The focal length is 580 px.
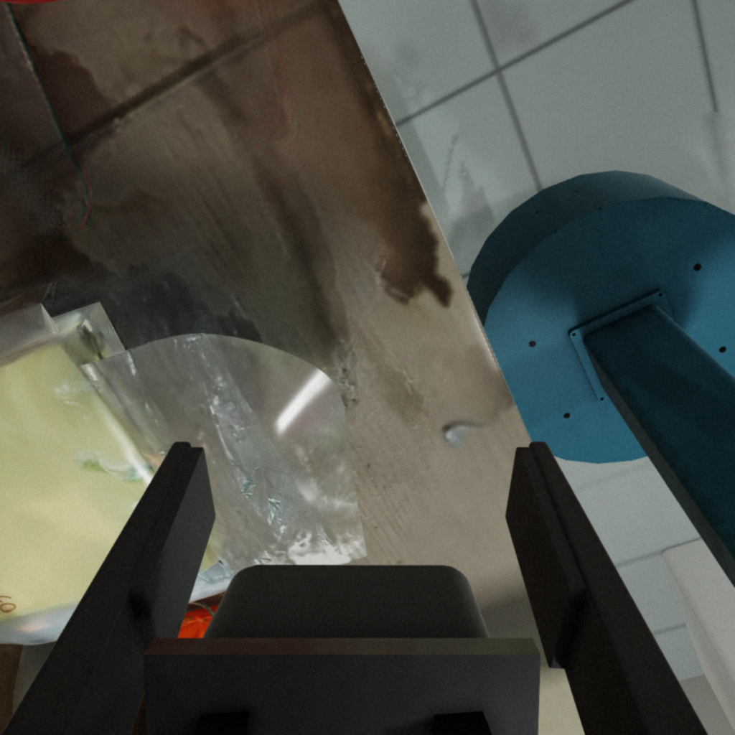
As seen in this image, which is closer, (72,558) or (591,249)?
(72,558)

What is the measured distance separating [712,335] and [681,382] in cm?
30.7

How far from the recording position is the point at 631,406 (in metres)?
0.870

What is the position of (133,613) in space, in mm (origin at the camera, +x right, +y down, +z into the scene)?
(-41, 43, 101)

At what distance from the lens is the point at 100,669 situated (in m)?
0.089

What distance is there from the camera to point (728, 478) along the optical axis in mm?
685

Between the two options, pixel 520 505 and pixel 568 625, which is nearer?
pixel 568 625

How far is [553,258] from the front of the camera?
3.314 feet

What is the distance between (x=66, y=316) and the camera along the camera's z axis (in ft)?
1.320

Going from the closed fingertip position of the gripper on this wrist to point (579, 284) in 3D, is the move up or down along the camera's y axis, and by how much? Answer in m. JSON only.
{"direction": "up", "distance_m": 0.176}

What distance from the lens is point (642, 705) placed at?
0.081 meters

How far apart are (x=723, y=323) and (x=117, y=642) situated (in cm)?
120.2

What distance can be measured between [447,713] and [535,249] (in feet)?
3.379

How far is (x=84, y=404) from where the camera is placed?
0.387 metres

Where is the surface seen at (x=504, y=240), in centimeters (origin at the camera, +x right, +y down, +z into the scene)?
(26.9, -24.8, 113.0)

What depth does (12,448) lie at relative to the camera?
15.84 inches

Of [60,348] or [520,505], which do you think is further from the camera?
[60,348]

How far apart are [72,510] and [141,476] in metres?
0.062

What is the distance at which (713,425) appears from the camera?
75.5 centimetres

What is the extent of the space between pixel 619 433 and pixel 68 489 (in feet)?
3.501

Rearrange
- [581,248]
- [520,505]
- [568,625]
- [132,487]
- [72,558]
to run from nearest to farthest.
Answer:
[568,625] < [520,505] < [132,487] < [72,558] < [581,248]

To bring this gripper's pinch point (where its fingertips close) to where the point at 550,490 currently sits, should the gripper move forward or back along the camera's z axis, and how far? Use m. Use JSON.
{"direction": "back", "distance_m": 0.020}

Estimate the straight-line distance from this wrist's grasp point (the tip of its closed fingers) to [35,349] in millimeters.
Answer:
312

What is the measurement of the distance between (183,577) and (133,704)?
0.079ft

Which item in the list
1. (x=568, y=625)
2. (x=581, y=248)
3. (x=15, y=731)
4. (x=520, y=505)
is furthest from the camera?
(x=581, y=248)

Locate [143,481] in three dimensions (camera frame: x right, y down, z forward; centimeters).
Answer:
(-16.2, 8.2, 41.8)

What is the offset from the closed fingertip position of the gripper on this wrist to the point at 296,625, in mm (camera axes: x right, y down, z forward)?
(-4, -7, -94)
